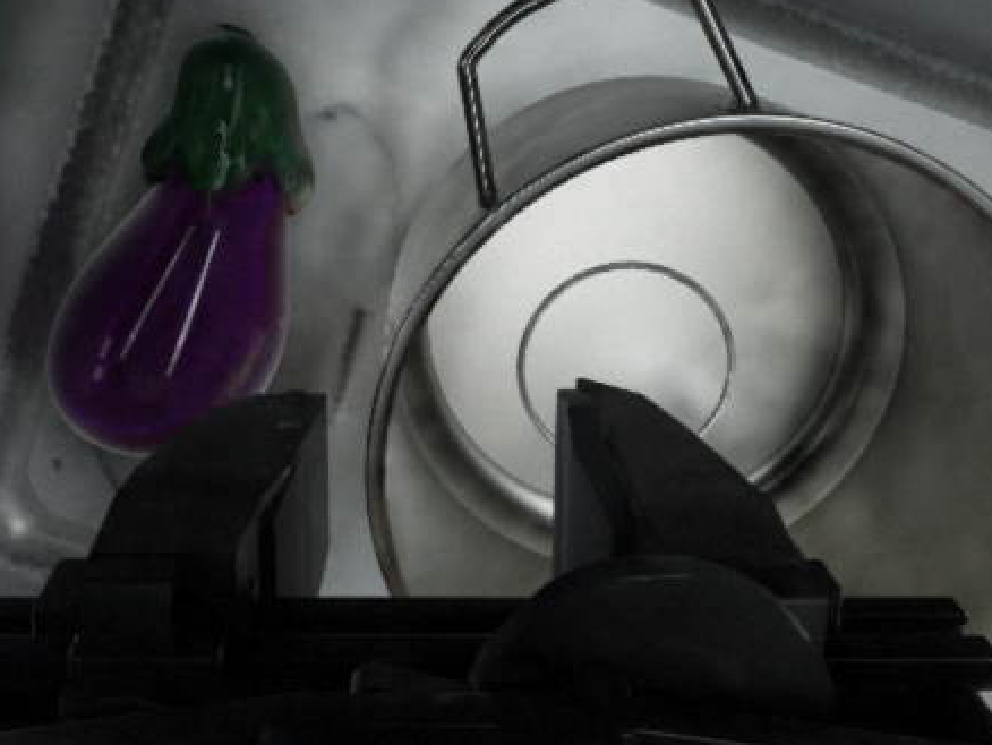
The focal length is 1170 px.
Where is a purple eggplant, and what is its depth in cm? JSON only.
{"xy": [218, 232], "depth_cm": 19.4}
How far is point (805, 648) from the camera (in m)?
0.09
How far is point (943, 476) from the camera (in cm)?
18.3
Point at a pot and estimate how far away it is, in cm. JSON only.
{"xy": [947, 426], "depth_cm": 18.5}
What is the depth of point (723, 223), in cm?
20.9
